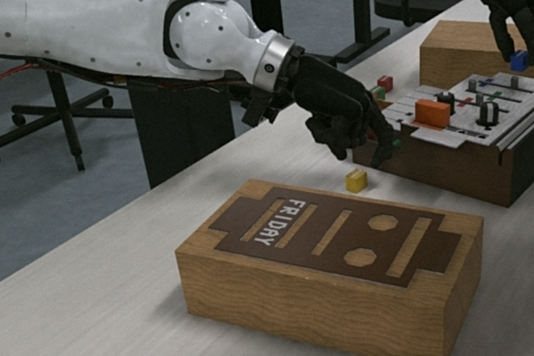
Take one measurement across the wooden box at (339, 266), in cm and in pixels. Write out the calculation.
True size ≈ 28.2 cm
Edges: (194, 231), (473, 298)
Apparent size = √((473 − 194)² + (298 − 231)²) = 287 px
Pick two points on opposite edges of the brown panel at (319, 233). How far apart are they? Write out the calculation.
True size ≈ 24.4 cm
Edges: (217, 217), (452, 256)
Apparent size = √((452 − 217)² + (256 − 217)²) = 238 px
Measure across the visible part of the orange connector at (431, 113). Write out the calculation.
True size ≈ 4.5 cm
Edges: (415, 110), (450, 117)
Apparent size = √((450 − 415)² + (117 − 110)²) = 36 px
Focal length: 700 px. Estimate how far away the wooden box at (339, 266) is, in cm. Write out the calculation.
Distance = focal length × true size ÷ apparent size = 700 × 28.2 ÷ 287 = 68.8 cm
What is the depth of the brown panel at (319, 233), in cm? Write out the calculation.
Distance = focal length × true size ÷ apparent size = 700 × 24.4 ÷ 238 = 71.8 cm
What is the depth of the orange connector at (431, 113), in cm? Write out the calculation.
Distance = focal length × true size ÷ apparent size = 700 × 4.5 ÷ 36 = 87.5 cm
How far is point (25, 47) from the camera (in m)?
0.738
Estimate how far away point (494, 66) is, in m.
1.132
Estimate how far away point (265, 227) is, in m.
0.701
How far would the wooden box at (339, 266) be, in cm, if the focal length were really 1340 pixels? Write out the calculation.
Distance = focal length × true size ÷ apparent size = 1340 × 28.2 ÷ 287 = 131.7 cm
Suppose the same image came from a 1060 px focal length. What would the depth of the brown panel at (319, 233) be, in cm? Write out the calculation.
Distance = focal length × true size ÷ apparent size = 1060 × 24.4 ÷ 238 = 108.7 cm
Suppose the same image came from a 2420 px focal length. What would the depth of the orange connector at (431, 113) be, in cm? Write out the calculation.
Distance = focal length × true size ÷ apparent size = 2420 × 4.5 ÷ 36 = 302.5 cm
